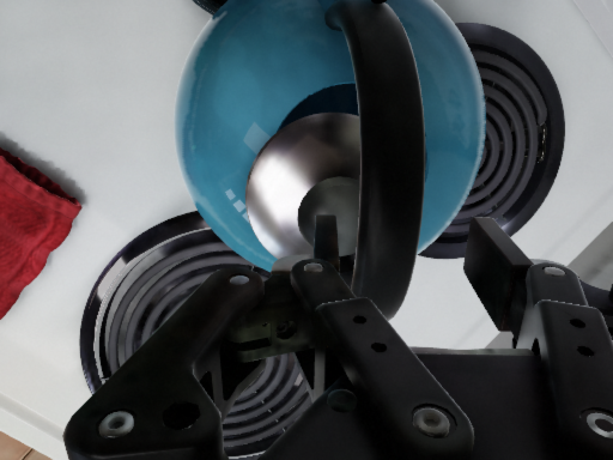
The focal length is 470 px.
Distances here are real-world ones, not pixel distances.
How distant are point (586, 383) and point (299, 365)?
6.6 cm

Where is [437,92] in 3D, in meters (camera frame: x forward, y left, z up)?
(0.251, -0.069, 0.073)

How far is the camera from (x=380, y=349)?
0.284 ft

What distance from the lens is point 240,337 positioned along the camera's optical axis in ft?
0.38

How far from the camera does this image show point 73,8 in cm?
31.7

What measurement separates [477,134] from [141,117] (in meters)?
0.23

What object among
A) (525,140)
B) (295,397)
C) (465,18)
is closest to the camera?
(465,18)

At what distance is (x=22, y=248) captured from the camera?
0.35 metres

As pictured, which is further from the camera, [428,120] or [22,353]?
[22,353]

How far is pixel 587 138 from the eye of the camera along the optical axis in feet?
1.34

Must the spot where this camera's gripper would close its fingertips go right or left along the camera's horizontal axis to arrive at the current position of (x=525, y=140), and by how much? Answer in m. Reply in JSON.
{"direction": "right", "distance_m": 0.148}

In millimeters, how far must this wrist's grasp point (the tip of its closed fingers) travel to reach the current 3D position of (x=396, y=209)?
12

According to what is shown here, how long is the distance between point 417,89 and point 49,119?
10.78 inches

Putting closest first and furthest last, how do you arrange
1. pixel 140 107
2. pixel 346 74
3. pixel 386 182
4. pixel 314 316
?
1. pixel 314 316
2. pixel 386 182
3. pixel 346 74
4. pixel 140 107

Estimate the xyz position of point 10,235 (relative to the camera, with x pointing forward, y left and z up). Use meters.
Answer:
(0.341, 0.213, -0.004)

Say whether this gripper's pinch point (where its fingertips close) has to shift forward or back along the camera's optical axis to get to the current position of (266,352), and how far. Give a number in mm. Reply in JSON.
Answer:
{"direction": "back", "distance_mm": 49}

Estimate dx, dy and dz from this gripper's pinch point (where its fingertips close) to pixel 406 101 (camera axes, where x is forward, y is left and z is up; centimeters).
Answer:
(0.3, -0.3, 4.9)

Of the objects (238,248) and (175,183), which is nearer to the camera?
(238,248)

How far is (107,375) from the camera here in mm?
395

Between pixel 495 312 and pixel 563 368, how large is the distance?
60 millimetres

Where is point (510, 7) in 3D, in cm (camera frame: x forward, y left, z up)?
(36.8, -15.8, 17.2)

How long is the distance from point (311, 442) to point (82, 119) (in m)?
0.33

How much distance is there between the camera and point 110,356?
382mm

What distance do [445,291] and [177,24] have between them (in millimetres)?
309

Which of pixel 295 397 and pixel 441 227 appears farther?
pixel 295 397

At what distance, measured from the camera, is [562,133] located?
1.322 ft

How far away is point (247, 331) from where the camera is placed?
11.6 centimetres
